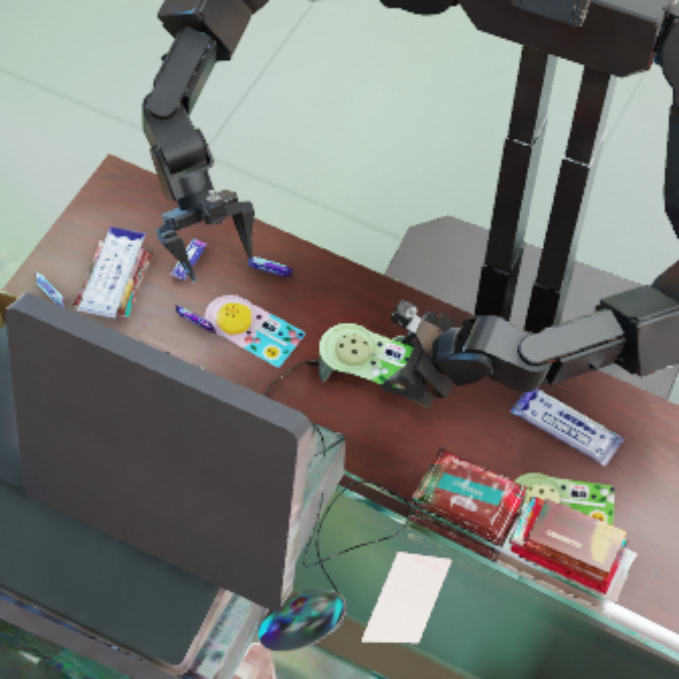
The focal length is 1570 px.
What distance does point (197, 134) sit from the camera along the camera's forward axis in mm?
2217

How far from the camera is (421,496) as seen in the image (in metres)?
2.151

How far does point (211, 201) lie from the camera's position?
2.168 meters

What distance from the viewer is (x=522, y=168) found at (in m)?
2.480

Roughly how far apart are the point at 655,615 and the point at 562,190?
691 millimetres

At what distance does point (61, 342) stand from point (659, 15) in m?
0.857

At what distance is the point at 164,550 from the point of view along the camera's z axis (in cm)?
186.2

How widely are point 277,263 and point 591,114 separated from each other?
0.539 meters

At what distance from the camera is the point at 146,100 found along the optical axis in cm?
222.8

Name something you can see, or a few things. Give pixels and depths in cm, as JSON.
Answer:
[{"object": "cash register", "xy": [213, 488], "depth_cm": 172.8}, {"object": "white card", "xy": [421, 580], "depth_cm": 210.3}]

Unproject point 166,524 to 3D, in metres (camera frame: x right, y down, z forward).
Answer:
(-0.200, 0.214, 1.822)

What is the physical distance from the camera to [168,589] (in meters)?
1.912

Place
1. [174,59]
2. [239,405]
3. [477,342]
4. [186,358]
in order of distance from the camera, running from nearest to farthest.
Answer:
[239,405] → [477,342] → [174,59] → [186,358]

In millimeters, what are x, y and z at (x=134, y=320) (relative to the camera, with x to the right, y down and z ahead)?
(-318, -30, 2452)

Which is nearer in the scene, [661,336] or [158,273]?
[661,336]

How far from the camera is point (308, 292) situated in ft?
8.163

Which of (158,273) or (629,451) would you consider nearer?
(629,451)

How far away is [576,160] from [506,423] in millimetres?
418
